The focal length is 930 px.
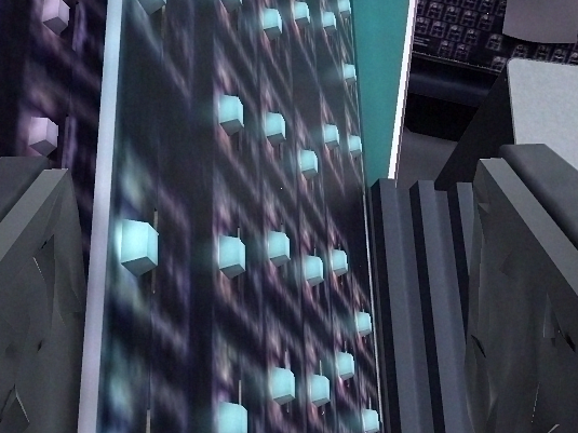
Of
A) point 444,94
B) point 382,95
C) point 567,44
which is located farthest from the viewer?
point 444,94

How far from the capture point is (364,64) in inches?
10.18

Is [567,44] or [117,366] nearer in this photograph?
[117,366]

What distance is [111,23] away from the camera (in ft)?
0.285

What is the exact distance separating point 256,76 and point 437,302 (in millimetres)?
88

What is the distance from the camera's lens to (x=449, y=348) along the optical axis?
198mm

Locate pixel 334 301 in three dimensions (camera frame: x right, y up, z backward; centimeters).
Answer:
(0.8, -1.5, -15.9)

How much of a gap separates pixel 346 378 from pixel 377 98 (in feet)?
0.379

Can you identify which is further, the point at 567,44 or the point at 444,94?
the point at 444,94

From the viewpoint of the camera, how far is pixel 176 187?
9.4cm

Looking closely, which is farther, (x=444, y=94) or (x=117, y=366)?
(x=444, y=94)

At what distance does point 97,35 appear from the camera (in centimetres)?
13.6

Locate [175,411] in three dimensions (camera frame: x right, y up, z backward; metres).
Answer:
(-0.010, -0.018, -0.084)

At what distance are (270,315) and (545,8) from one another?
926 millimetres

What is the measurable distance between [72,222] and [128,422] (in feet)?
0.054

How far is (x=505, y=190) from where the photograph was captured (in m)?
0.068

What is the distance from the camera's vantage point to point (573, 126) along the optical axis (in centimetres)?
83.2

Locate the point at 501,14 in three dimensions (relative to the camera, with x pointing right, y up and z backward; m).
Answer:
(0.228, 0.216, -0.997)

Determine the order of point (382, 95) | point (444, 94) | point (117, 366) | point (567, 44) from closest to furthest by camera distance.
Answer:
point (117, 366), point (382, 95), point (567, 44), point (444, 94)

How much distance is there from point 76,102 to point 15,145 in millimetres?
16

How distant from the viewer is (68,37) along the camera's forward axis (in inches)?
5.07

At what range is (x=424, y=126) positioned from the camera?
3.829 ft

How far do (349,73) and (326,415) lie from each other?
3.66 inches
